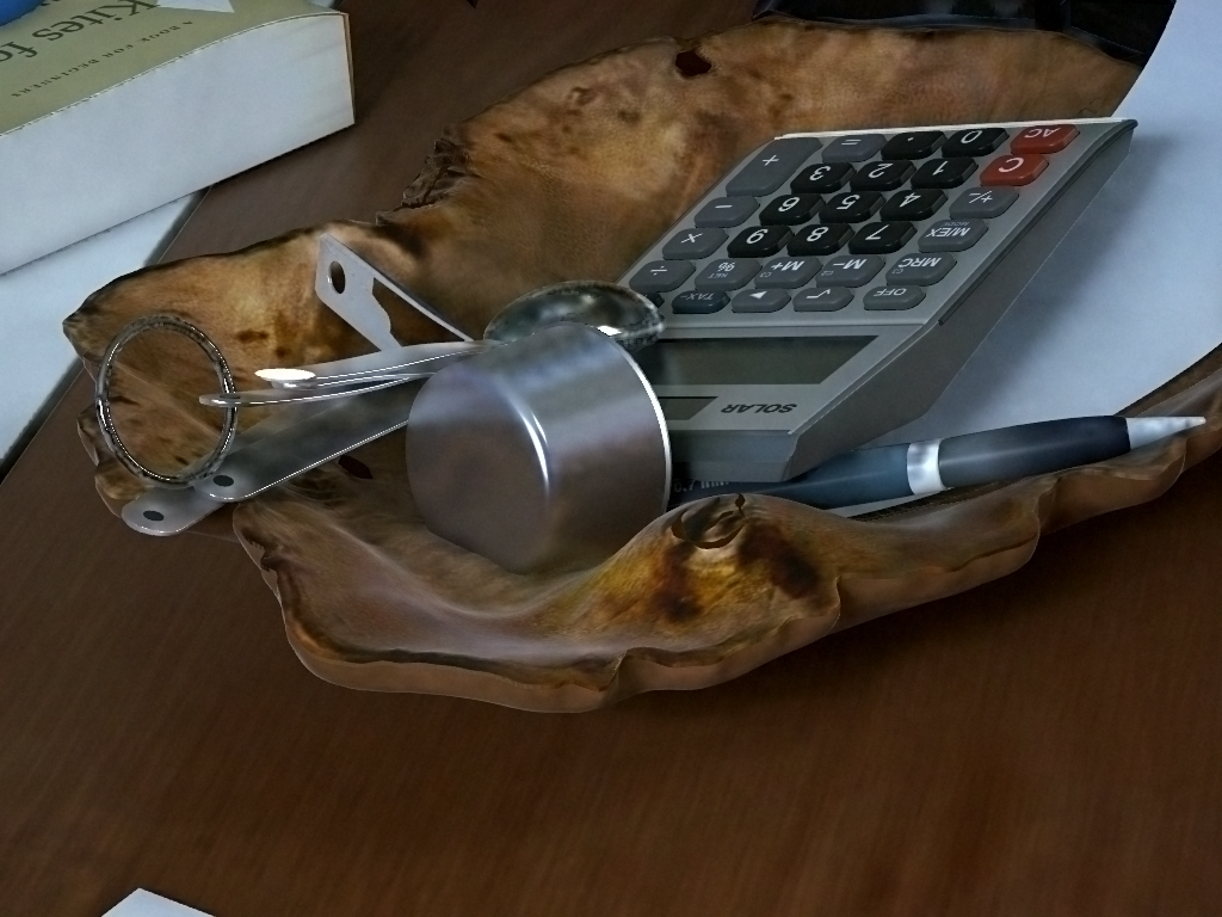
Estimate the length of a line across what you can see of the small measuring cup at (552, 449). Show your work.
Physical span ≈ 5.5 cm
Edges: (416, 506), (659, 406)
Apparent span = √((659 - 416)² + (506 - 406)²) = 263 px
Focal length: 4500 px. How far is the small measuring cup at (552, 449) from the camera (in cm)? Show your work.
Depth = focal length × physical span / apparent span = 4500 × 5.5 / 263 = 94.1 cm
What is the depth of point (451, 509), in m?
0.92
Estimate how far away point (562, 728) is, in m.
0.91
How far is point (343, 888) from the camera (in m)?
0.86
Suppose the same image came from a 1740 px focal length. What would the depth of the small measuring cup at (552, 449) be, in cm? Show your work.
Depth = focal length × physical span / apparent span = 1740 × 5.5 / 263 = 36.4 cm
